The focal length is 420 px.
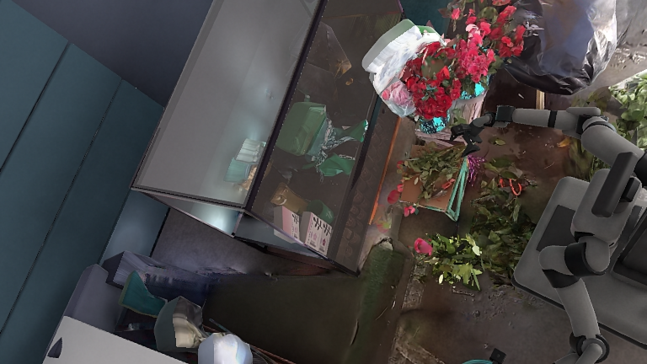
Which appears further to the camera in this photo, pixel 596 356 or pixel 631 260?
pixel 631 260

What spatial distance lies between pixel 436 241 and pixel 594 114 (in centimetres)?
78.6

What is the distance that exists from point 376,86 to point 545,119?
615 mm

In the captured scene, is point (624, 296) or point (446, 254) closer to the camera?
point (624, 296)

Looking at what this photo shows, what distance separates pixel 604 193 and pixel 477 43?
2.340 ft

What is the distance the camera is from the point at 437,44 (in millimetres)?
1488

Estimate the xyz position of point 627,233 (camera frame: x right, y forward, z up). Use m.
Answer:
(0.860, 1.200, -0.147)

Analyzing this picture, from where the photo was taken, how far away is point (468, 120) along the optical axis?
6.162 ft

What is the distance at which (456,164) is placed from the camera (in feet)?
5.948

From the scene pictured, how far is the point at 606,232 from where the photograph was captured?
112.6cm

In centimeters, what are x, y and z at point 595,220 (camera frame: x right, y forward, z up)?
(73.4, 114.5, -10.4)

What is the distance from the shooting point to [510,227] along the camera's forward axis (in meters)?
1.865

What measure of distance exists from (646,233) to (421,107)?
0.776m

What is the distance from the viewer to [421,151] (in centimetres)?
186.4

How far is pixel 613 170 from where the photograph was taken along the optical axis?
1053 mm

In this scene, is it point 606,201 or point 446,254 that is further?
point 446,254

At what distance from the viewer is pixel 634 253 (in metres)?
1.247
